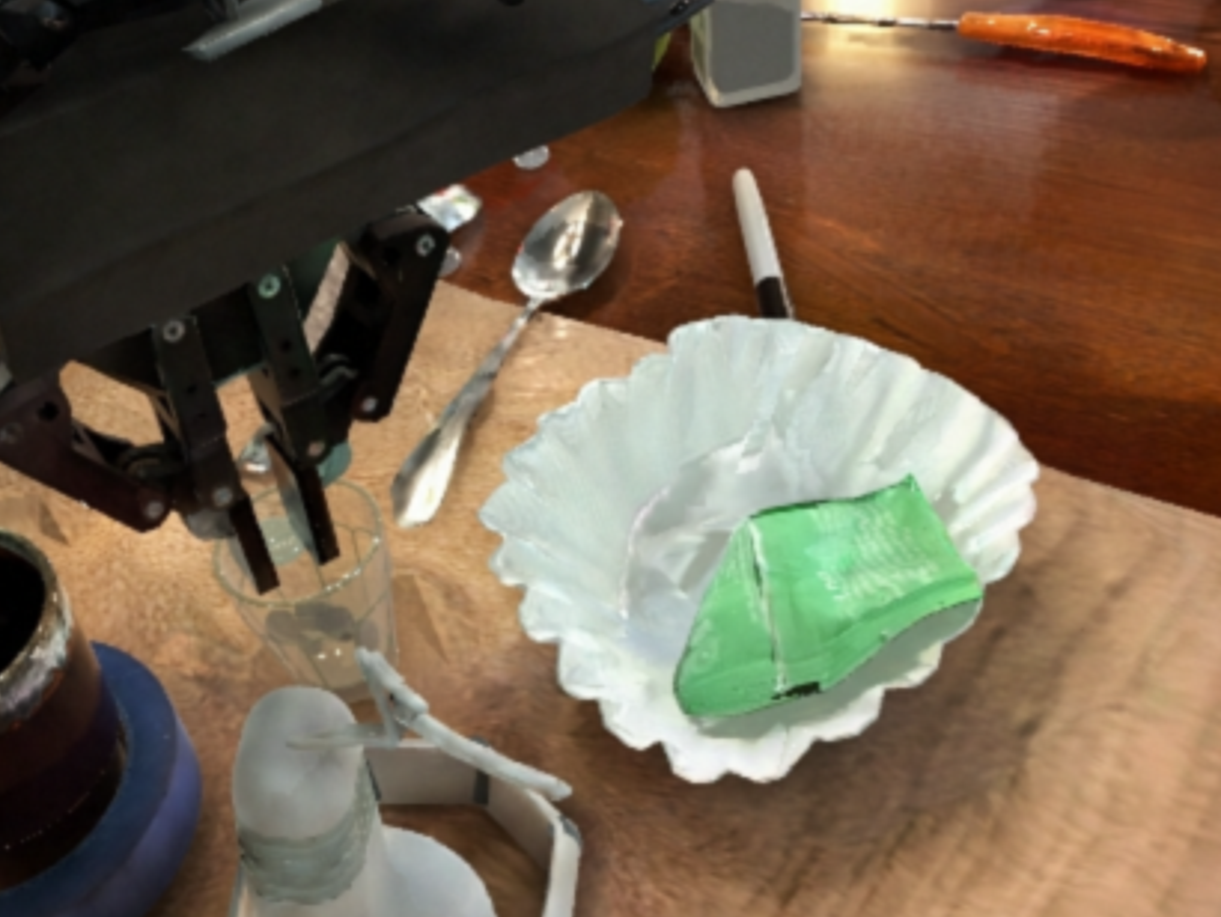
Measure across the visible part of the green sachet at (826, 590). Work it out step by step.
Real size ~ 7.7 cm
Edges: (691, 630), (958, 552)
Apparent size = sqrt((958 - 691)**2 + (630 - 552)**2) = 278 px
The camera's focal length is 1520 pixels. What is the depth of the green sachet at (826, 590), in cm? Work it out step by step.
Depth = focal length * real size / apparent size = 1520 * 7.7 / 278 = 42.1 cm
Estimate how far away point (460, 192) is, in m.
0.676
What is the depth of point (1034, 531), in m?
0.472
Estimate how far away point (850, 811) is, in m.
0.410
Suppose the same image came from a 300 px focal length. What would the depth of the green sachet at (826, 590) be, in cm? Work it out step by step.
Depth = focal length * real size / apparent size = 300 * 7.7 / 278 = 8.3 cm
